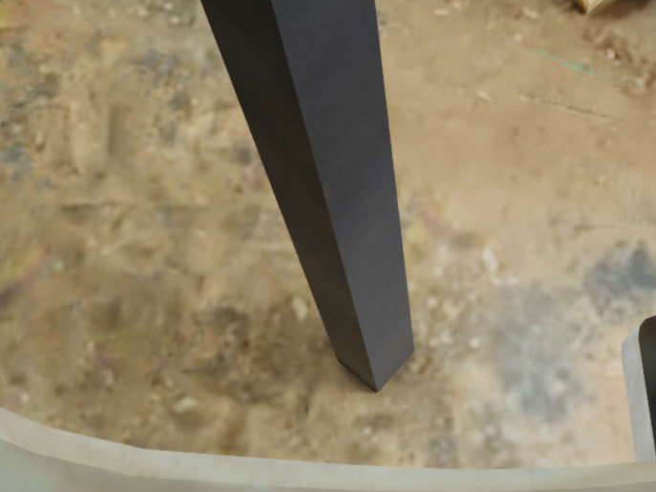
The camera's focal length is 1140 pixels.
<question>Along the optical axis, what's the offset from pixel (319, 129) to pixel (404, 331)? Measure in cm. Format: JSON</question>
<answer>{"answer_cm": 46.3}</answer>
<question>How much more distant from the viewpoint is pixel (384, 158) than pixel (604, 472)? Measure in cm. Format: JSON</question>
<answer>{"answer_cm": 56.4}</answer>
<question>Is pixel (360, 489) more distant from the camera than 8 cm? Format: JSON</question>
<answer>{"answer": true}</answer>
